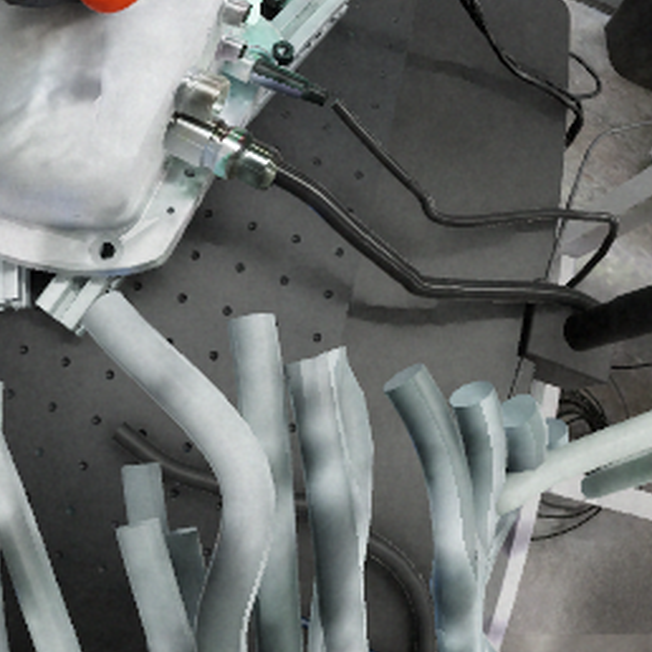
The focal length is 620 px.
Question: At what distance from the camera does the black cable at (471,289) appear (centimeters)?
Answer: 32.5

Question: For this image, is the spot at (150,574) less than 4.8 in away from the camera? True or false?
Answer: True

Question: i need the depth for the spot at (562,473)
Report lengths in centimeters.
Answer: 8.5

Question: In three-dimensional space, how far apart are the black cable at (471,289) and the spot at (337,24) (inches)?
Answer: 7.8

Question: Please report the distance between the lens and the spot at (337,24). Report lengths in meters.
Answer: 0.382

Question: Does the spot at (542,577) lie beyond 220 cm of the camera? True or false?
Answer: False

